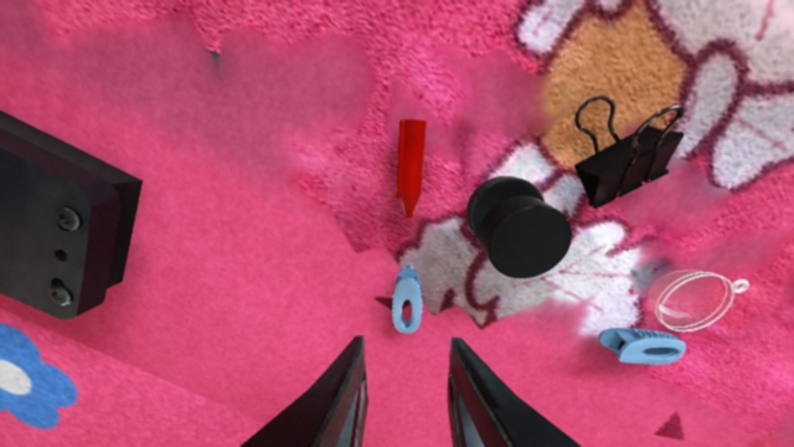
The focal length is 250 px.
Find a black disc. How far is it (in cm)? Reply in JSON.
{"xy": [531, 231], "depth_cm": 9.2}
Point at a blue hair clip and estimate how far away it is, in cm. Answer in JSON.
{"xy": [408, 275], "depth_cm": 12.1}
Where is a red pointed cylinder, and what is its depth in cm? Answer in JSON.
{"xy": [413, 155], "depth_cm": 9.9}
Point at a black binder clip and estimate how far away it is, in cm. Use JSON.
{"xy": [606, 173], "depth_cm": 9.1}
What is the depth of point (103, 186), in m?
0.10
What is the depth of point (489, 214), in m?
0.10
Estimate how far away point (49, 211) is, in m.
0.10
